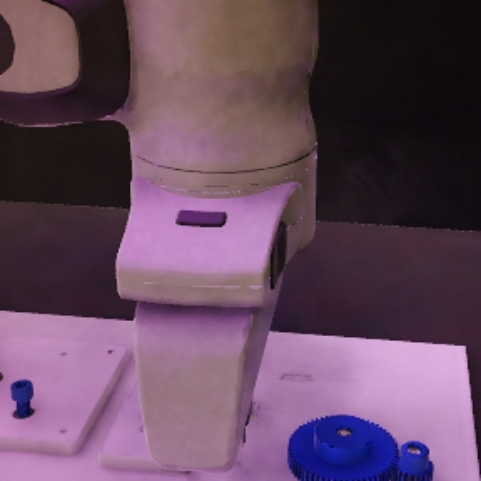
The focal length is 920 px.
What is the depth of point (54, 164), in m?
1.701
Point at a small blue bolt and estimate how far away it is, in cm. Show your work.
Pixel: (25, 391)
Edge pixels: (21, 379), (21, 417)
Apparent size = 417 - 379 = 38 px
True size ≈ 2.2 cm
Distance from the camera = focal length · true size / apparent size = 920 · 2.2 / 38 = 53.3 cm
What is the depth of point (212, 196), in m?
0.400
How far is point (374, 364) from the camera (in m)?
0.617
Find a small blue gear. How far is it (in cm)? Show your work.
Pixel: (410, 461)
Edge pixels: (395, 460), (432, 460)
Apparent size = 432 - 395 = 37 px
True size ≈ 2.0 cm
Distance from the camera = focal length · true size / apparent size = 920 · 2.0 / 37 = 49.7 cm
